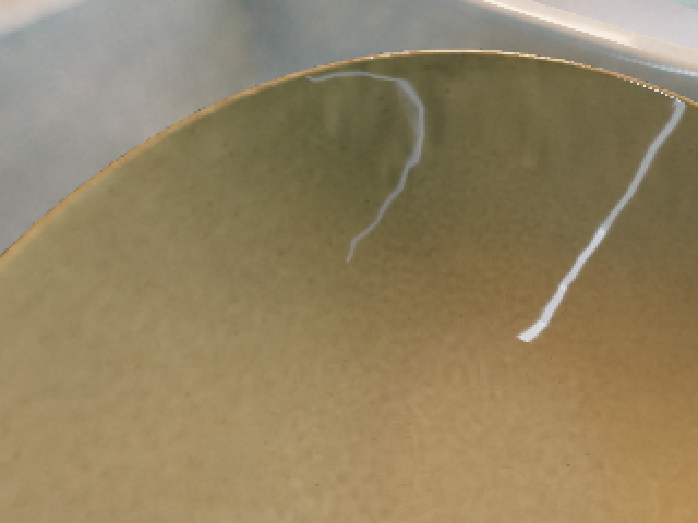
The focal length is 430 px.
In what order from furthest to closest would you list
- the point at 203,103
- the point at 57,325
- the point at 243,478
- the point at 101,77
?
the point at 203,103 > the point at 101,77 > the point at 243,478 > the point at 57,325

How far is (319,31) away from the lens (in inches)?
9.52

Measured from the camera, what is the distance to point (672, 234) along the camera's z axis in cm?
12.4

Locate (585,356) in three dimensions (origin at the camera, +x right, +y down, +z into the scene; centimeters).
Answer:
(8.7, 3.4, 14.2)

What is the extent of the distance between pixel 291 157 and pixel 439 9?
0.121 m

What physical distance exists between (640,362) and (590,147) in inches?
3.05

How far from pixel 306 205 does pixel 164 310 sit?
0.046 meters

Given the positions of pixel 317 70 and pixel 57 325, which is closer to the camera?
pixel 57 325

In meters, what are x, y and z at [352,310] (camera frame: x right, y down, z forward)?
(0.004, 0.015, 0.151)

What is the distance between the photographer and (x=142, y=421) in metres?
0.115

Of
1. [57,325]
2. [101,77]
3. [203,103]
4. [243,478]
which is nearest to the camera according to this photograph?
[57,325]

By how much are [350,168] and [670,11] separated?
544mm

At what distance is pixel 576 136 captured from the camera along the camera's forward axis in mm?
132

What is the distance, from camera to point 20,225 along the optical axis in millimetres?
223

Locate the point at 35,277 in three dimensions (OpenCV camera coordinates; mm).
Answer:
(-57, 2, 103)

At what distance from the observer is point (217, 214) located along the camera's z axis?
4.98 inches

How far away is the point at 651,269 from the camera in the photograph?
5.13 inches

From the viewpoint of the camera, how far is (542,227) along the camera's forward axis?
147mm

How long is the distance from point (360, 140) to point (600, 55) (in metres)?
0.118

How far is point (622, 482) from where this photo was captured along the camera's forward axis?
12.5cm

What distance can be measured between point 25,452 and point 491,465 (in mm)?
113

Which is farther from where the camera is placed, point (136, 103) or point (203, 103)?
point (203, 103)

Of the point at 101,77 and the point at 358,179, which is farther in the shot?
the point at 101,77
